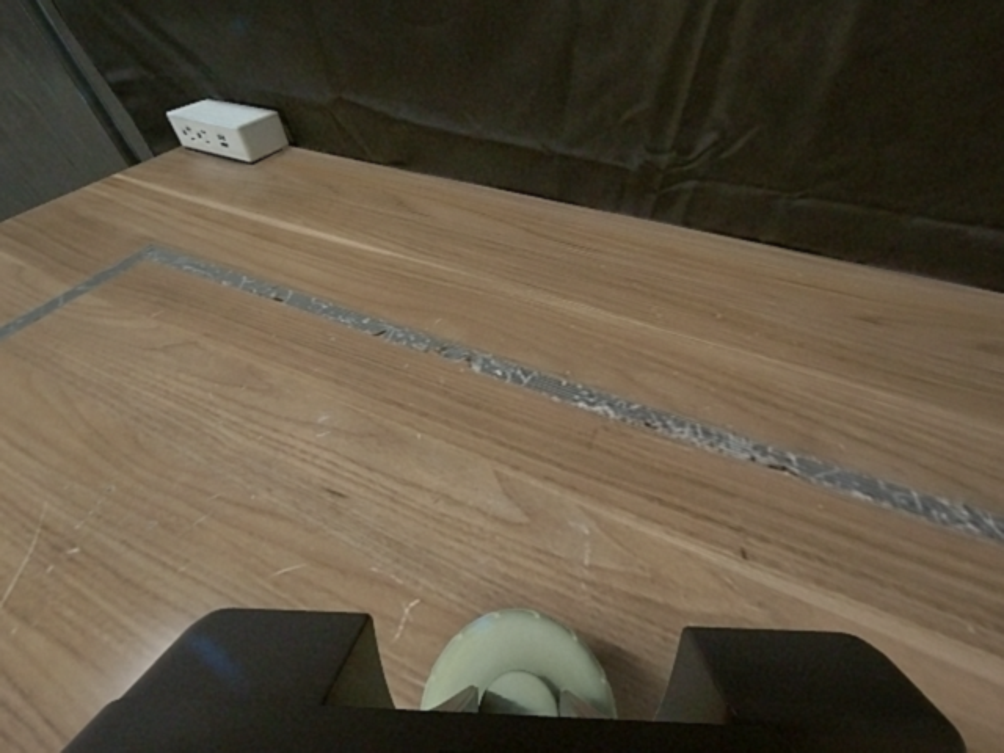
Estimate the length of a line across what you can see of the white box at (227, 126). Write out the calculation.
Real size ≈ 8.2 cm
Opposite edges: (222, 158), (232, 103)
Size in pixels = sqrt((232 - 222)^2 + (158 - 103)^2) = 56 px
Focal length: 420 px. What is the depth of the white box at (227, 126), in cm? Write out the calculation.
Depth = focal length * real size / size in pixels = 420 * 8.2 / 56 = 61.5 cm
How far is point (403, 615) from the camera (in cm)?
21.9
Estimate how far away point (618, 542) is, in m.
0.241
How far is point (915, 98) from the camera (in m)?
0.314
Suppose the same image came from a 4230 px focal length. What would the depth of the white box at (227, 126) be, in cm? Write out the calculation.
Depth = focal length * real size / size in pixels = 4230 * 8.2 / 56 = 619.4 cm
